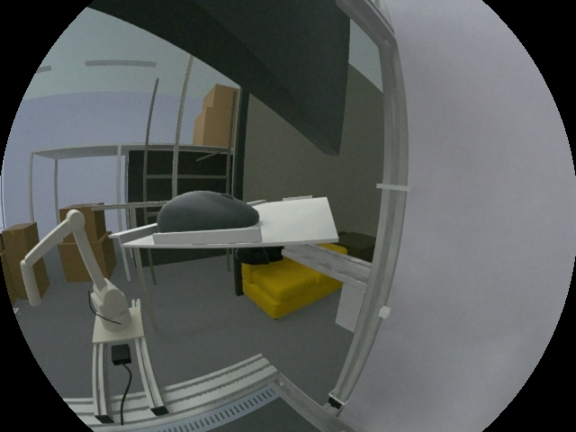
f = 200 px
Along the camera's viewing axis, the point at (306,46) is eighty-two millimetres out.
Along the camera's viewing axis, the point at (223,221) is one hundred forty-two millimetres out.
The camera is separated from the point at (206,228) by one hundred forty-three millimetres.
